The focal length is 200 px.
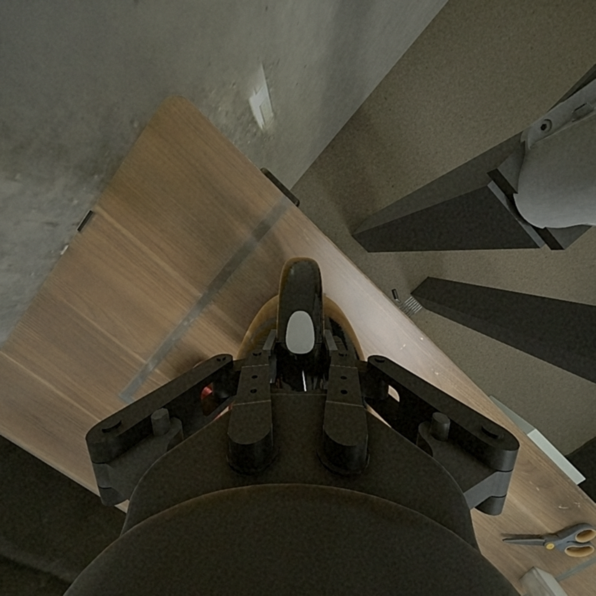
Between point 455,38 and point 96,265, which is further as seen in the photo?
point 455,38

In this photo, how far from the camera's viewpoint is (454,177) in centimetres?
46.2

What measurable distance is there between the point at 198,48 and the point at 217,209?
0.210m

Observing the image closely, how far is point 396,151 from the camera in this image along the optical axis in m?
1.072

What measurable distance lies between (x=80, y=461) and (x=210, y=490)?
659 mm

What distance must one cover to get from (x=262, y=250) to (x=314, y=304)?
0.227 metres

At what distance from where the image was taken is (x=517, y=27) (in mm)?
958

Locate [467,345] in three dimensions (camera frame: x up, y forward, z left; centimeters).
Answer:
(-30.1, 129.4, -107.1)

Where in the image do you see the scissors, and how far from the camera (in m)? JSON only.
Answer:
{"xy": [571, 533], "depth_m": 0.443}

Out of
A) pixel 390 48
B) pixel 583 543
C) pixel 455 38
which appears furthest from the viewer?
pixel 455 38

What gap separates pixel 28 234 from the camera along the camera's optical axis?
0.928 ft

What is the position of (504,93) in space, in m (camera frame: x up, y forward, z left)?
(1.015, 1.013, -1.026)

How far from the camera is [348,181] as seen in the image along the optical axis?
110.6cm

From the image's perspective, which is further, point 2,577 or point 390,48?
point 390,48

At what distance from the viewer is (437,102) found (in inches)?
40.32

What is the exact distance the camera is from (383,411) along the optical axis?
9.8 cm

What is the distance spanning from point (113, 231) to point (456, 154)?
1496 mm

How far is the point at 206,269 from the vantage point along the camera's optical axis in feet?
1.130
